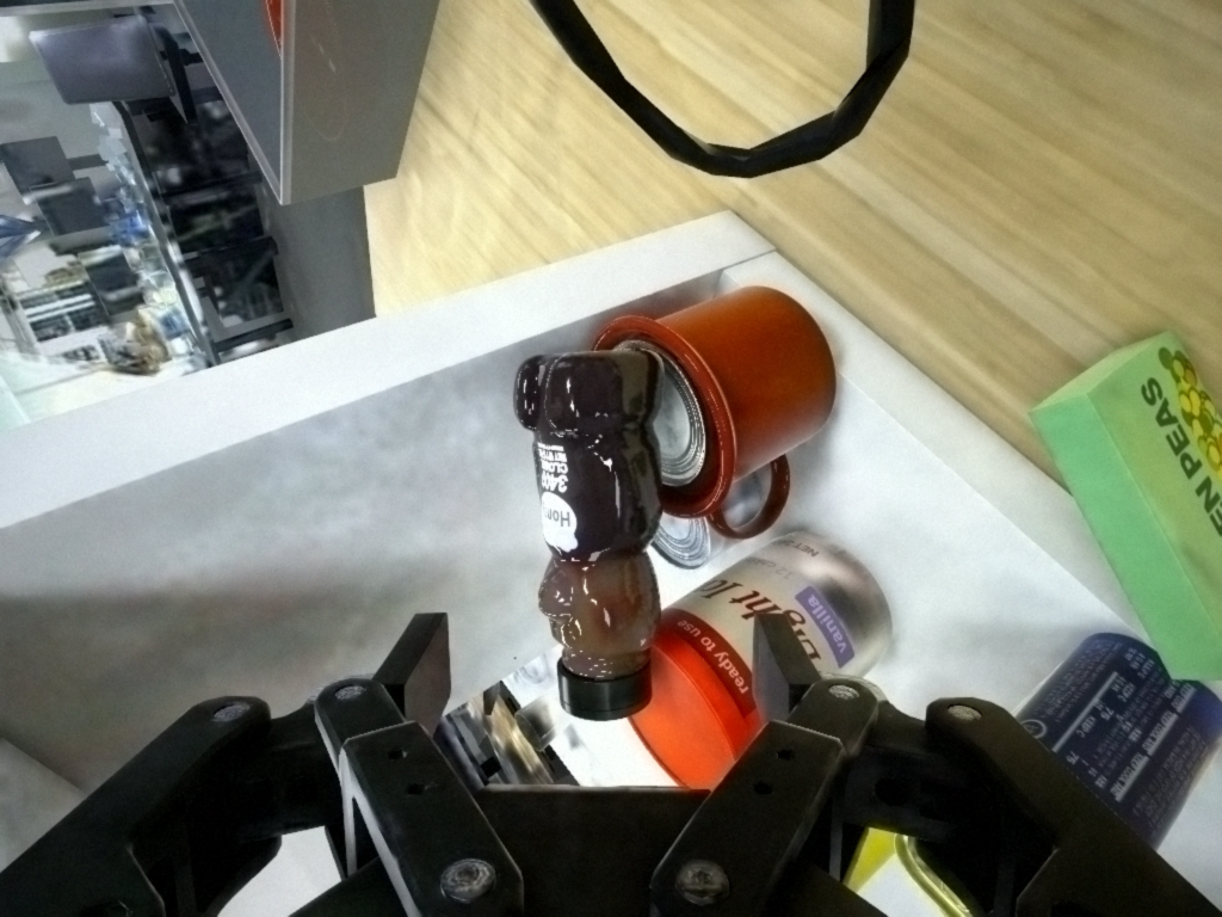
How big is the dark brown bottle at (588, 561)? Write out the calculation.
Physical size ≈ 13.1 cm
Edges: (588, 351), (588, 679)
Size in the image = 679 − 351 = 328 px
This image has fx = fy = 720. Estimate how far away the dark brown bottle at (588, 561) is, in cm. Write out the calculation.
Depth = focal length × physical size / size in the image = 720 × 13.1 / 328 = 28.8 cm
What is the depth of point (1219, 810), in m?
0.261
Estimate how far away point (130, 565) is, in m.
0.247
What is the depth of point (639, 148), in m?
0.422
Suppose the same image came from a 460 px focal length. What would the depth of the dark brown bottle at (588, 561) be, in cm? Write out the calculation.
Depth = focal length × physical size / size in the image = 460 × 13.1 / 328 = 18.4 cm
